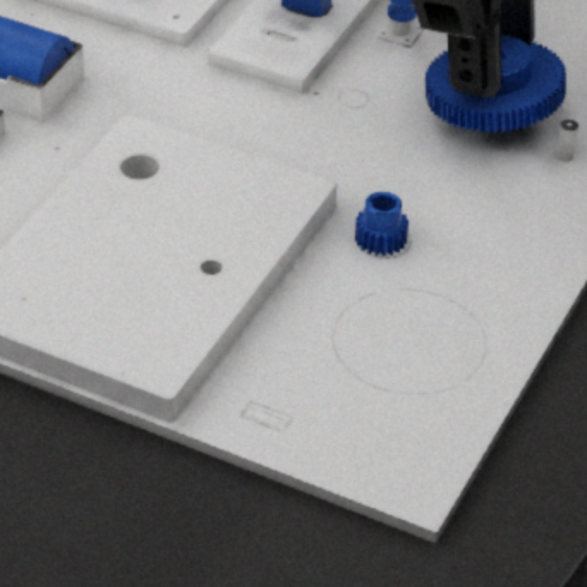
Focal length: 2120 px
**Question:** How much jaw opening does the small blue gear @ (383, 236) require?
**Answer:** 2.2 cm.

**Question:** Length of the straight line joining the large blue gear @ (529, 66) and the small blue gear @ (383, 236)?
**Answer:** 11.2 cm.

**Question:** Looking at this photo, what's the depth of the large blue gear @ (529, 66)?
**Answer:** 93.3 cm.

